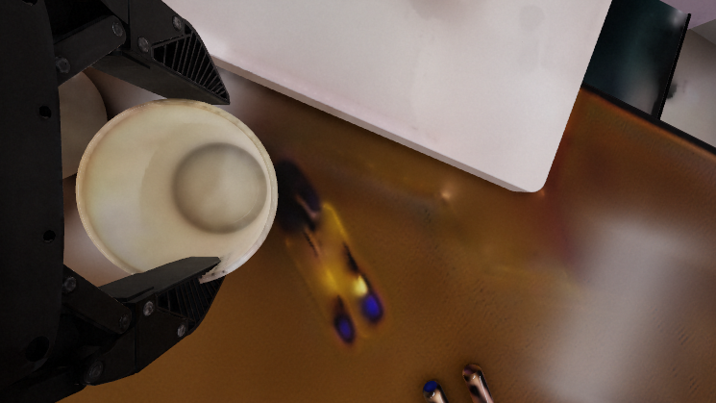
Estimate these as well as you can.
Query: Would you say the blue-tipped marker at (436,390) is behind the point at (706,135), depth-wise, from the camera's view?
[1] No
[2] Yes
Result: [1]
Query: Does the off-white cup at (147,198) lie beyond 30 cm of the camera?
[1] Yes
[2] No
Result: [2]
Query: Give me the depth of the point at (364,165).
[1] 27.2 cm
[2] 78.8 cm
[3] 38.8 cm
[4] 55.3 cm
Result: [1]
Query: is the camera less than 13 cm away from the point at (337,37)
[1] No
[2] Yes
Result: [1]
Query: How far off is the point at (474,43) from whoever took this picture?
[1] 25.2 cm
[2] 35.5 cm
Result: [1]
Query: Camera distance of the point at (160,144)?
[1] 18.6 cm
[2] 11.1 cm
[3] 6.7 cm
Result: [1]
